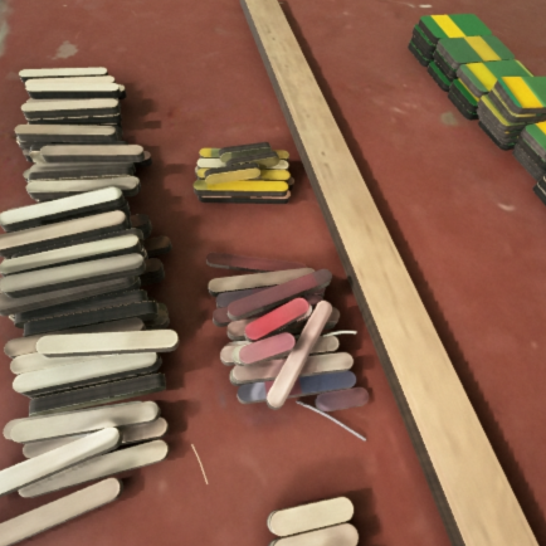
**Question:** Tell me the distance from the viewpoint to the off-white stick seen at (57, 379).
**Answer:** 13.7 centimetres or so.

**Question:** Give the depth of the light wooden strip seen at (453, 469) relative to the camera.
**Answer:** The light wooden strip seen at (453, 469) sits about 14.1 centimetres away.

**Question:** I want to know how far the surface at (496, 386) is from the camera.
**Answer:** 17.0 centimetres.

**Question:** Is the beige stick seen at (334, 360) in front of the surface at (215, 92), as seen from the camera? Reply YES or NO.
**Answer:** YES.

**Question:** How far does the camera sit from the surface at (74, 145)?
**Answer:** Approximately 19.8 centimetres.

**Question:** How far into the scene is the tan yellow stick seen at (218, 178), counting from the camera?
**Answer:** The depth is 19.4 centimetres.

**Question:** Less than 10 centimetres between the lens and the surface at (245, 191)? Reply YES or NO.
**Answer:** NO.

